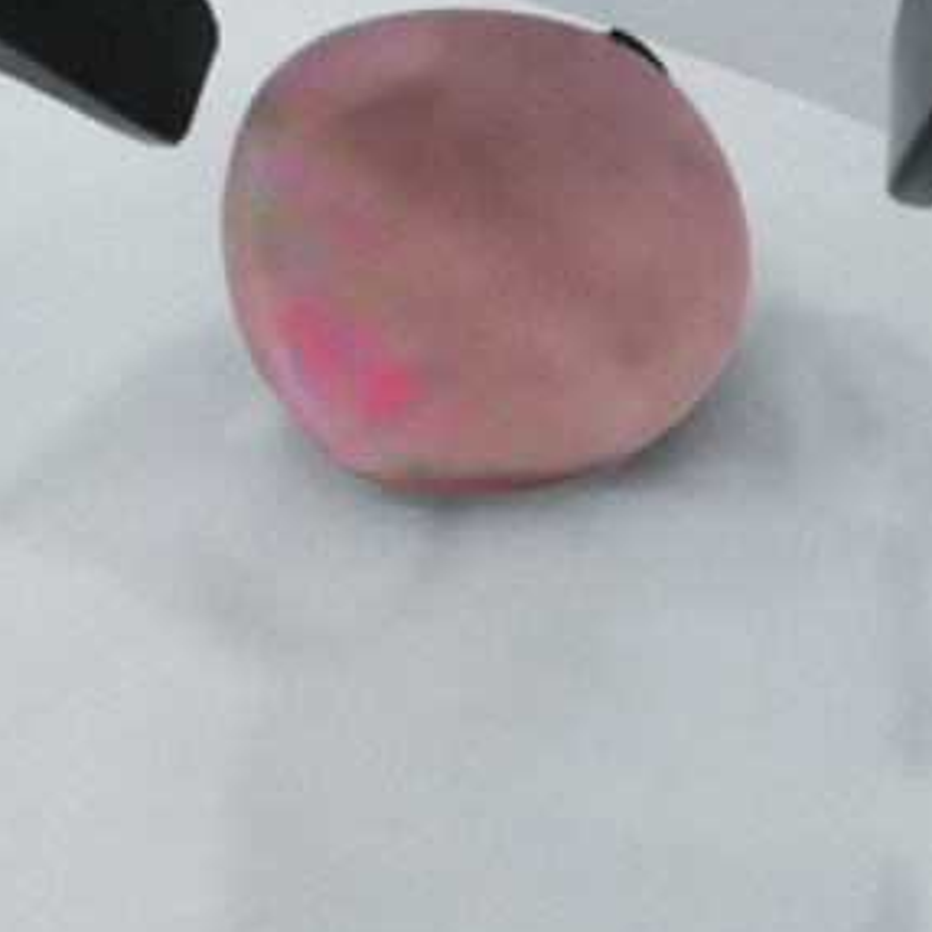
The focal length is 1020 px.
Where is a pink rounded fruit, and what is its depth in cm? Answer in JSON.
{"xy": [532, 223], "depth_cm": 10.3}
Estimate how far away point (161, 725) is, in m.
0.10
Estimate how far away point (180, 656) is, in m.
0.11
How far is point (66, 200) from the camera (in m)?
0.22
